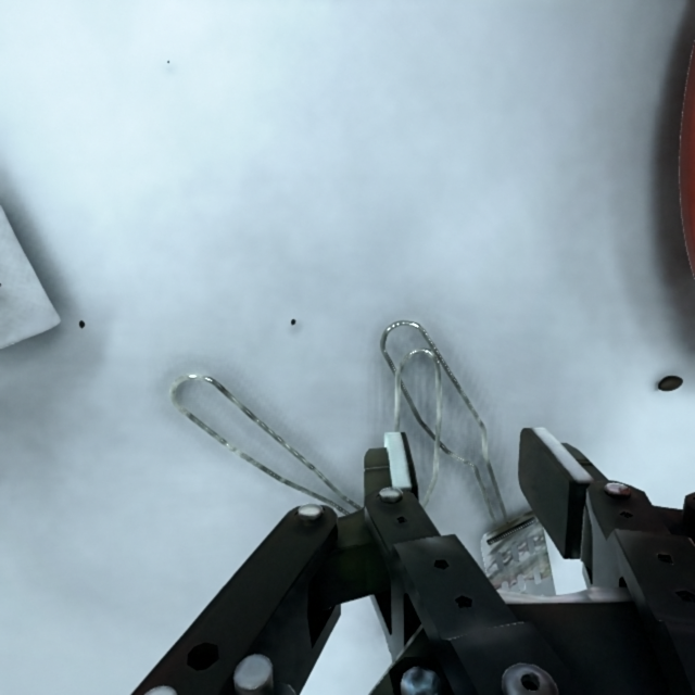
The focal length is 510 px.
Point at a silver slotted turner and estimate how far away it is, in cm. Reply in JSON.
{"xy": [540, 559], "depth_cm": 23.2}
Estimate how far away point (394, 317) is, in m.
0.179
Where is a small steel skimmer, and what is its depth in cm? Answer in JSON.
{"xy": [433, 356], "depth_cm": 17.7}
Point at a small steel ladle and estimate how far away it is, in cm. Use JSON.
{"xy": [254, 462], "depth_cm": 18.6}
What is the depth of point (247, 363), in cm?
17.4
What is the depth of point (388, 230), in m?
0.168
